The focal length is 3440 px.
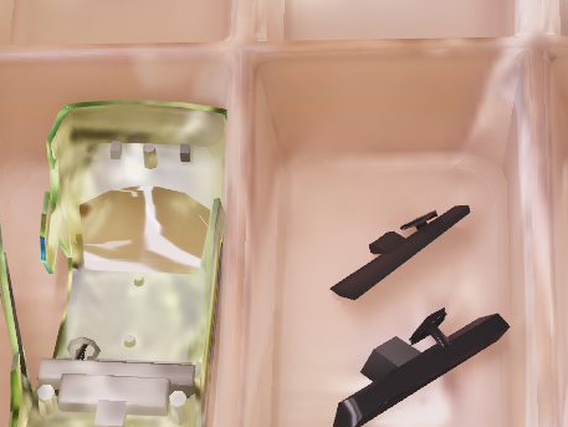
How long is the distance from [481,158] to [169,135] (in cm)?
8.6

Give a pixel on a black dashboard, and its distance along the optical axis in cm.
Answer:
(399, 252), 92.7 cm

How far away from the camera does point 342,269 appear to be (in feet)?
3.065

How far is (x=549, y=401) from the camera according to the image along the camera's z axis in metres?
0.860

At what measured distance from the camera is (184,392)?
2.944 feet

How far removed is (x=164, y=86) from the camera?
3.083 ft

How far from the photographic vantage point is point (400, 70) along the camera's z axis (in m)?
0.933

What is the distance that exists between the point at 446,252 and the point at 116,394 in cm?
10.4

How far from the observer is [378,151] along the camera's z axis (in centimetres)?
95.4

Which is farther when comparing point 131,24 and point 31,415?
point 131,24

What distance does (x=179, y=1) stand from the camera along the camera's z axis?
1.000m

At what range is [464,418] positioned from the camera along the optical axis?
0.901 metres

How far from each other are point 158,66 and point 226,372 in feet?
0.338

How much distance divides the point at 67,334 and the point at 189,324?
0.033m

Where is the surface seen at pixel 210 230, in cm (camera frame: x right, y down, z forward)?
(-1.9, 0.5, 90.4)

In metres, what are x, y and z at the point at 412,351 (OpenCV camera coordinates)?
(0.034, 0.036, 0.909)
